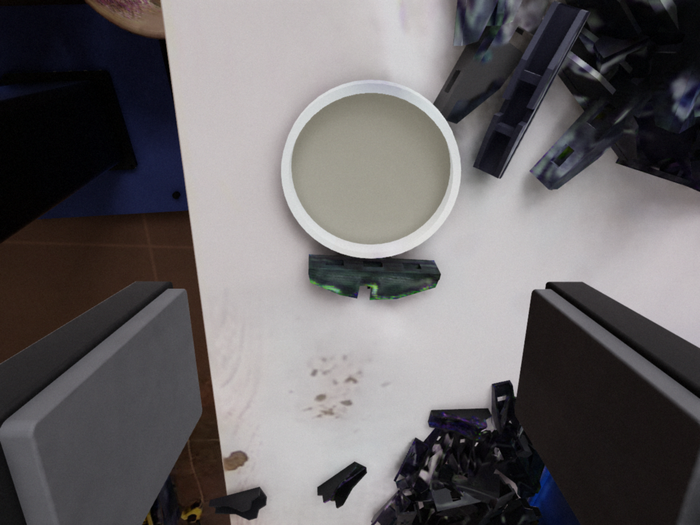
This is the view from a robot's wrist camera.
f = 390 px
Distance of the surface at (122, 79) from the lens?
Answer:
799 mm
Determine whether the surface at (384, 259) or the surface at (383, 186) is closer to the camera.
Answer:
the surface at (383, 186)
Does the surface at (641, 451) appear closer to the camera than the surface at (1, 214) in this picture?
Answer:
yes
Estimate depth: the surface at (666, 58).
Answer:
158 mm
